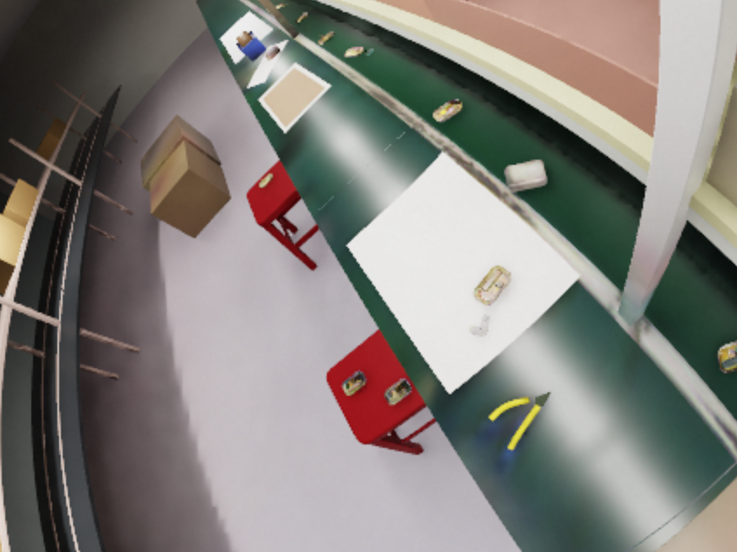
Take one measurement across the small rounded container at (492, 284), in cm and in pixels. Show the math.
True size: about 8.7 cm
Opposite edges: (479, 301), (505, 269)
Size in the image = sqrt((505 - 479)^2 + (301 - 269)^2) = 41 px
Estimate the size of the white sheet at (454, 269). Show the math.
True size: about 34.7 cm
Opposite edges: (400, 322), (513, 213)
Size in the image = sqrt((513 - 400)^2 + (322 - 213)^2) = 157 px
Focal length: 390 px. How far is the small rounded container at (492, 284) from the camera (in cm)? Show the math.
Distance = focal length * true size / size in the image = 390 * 8.7 / 41 = 82.8 cm
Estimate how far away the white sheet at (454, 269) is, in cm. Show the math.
Distance = focal length * true size / size in the image = 390 * 34.7 / 157 = 86.2 cm
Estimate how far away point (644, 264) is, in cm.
40.4
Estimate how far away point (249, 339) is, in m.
2.10
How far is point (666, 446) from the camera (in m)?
0.51
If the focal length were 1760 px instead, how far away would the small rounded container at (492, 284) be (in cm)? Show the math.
Distance = focal length * true size / size in the image = 1760 * 8.7 / 41 = 373.5 cm
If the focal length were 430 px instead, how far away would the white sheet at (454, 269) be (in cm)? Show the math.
Distance = focal length * true size / size in the image = 430 * 34.7 / 157 = 95.0 cm
